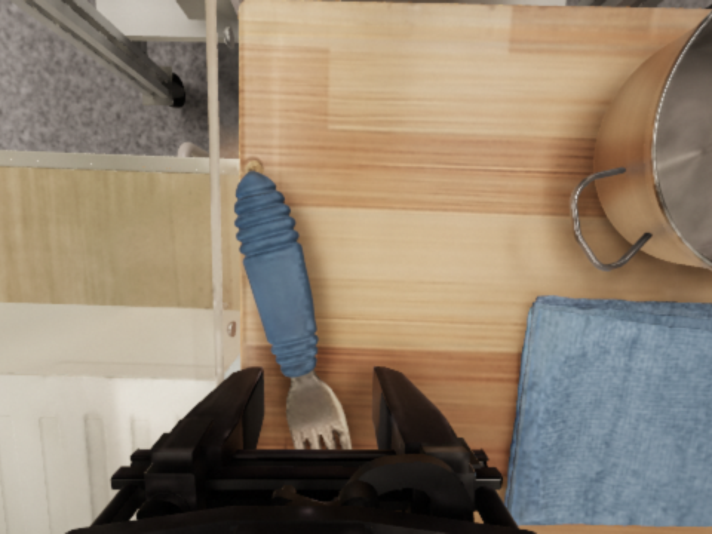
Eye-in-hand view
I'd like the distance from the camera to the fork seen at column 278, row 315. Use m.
0.11 metres.
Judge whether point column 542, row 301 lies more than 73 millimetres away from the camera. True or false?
True.
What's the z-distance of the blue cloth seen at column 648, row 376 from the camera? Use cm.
14 centimetres.
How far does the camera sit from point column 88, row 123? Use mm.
582 millimetres.
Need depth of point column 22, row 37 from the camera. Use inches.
22 inches.
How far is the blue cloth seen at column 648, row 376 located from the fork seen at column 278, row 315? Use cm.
16 centimetres.
